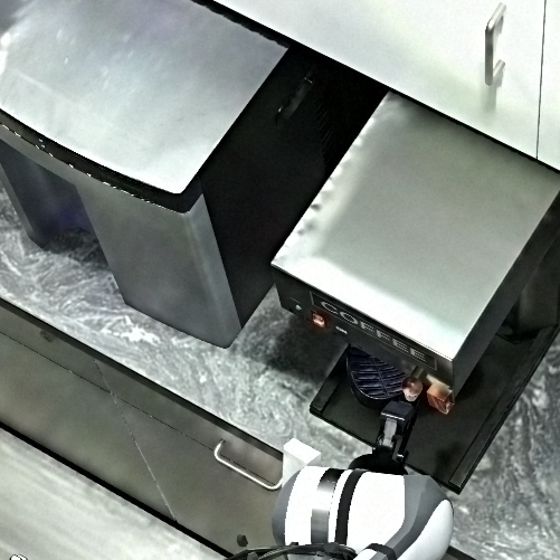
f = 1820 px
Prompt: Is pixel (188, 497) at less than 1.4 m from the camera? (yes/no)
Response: No

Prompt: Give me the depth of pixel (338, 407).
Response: 2.23 m

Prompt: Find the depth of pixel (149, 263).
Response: 2.14 m

